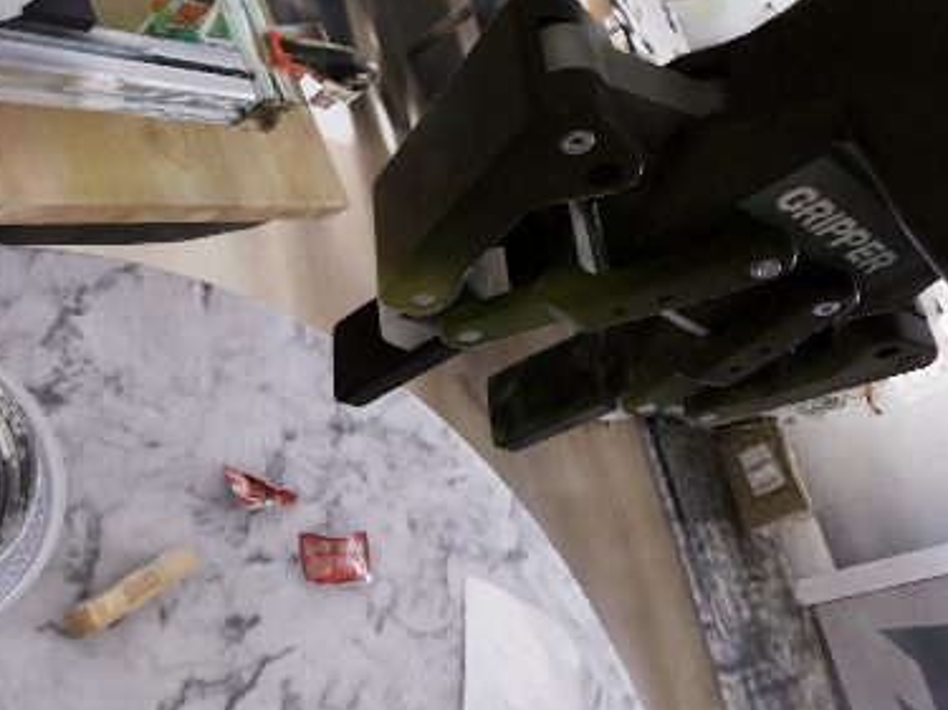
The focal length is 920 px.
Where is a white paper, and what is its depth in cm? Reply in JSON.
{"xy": [519, 660], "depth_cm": 75.3}
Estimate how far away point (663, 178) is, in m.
0.15
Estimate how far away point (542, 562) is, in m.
0.84
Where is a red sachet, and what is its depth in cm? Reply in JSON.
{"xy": [317, 552], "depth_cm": 63.3}
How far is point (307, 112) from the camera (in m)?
0.76
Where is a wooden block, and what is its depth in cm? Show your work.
Position in the image: (173, 562)
Endpoints: (68, 630), (194, 554)
Size in pixels = √((194 − 68)² + (630 − 554)²) = 147 px
Physical size ≈ 7.8 cm
Depth = focal length × physical size / size in pixels = 920 × 7.8 / 147 = 48.8 cm
